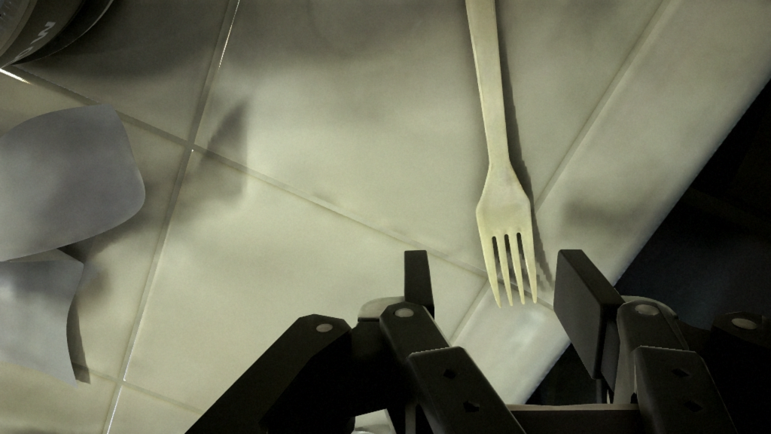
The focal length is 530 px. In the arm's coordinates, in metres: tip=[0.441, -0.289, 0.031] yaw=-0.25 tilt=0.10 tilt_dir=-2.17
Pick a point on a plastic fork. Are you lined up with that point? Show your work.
Plastic fork: pixel (501, 198)
Spot straight below the gripper: (470, 189)
Gap right in the image ≈ 0.014 m
Gap up in the image ≈ -0.003 m
Image right, in the arm's axes = (cos(yaw), sin(yaw)) = (cos(-0.25), sin(-0.25)) = (0.969, -0.247)
Image up, in the arm's axes = (-sin(yaw), cos(yaw)) = (0.247, 0.969)
Move = gap right × image right + gap up × image up = 0.014 × (0.969, -0.247) + (-0.003) × (0.247, 0.969) = (0.013, -0.006) m
Goal = tip + move = (0.441, -0.289) + (0.013, -0.006) = (0.454, -0.295) m
Distance to move = √(0.013² + (-0.006)²) = 0.014 m
Lined up (within 0.02 m)? 0.014 < 0.02, so yes
